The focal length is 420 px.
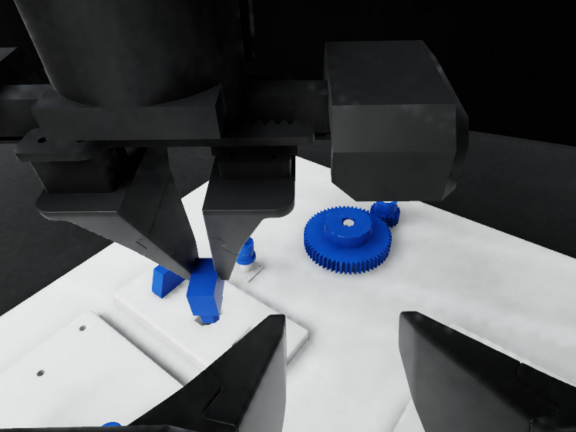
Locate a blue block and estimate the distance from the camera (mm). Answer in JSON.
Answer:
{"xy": [202, 274], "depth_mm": 189}

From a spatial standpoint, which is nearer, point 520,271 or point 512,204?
point 520,271

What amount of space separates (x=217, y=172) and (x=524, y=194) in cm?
31.1

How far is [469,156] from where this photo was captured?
405 millimetres

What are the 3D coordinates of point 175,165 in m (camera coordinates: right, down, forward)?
(-0.110, -0.049, 0.409)

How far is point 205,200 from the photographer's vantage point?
13.4cm

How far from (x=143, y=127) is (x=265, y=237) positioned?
0.207 metres

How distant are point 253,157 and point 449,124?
6.1 cm

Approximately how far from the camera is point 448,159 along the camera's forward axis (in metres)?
0.114

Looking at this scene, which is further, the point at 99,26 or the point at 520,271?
the point at 520,271

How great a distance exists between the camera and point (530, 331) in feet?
0.800

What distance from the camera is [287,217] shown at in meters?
0.332

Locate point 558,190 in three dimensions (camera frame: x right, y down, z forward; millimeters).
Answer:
(234, -22, 357)

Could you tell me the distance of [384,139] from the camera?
4.43 inches

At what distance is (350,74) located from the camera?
0.414ft

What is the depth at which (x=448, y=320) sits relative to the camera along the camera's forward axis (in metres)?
0.252

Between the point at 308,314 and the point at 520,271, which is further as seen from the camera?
the point at 520,271

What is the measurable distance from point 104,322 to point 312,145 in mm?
263
